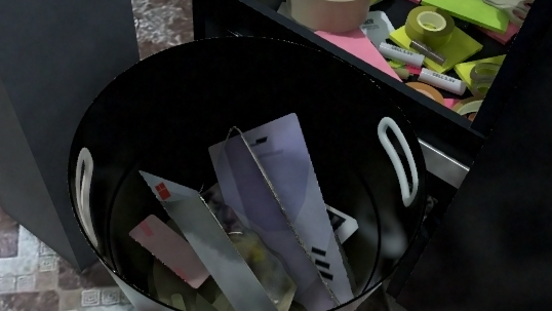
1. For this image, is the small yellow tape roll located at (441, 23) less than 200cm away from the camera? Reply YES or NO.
YES
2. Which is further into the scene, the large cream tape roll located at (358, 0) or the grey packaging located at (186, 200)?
the large cream tape roll
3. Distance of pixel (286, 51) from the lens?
57cm
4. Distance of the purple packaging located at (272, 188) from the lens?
57cm
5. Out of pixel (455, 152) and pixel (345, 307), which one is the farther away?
pixel (455, 152)
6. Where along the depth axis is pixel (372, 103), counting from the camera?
55cm
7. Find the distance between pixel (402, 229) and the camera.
49cm
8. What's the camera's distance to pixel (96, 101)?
50cm
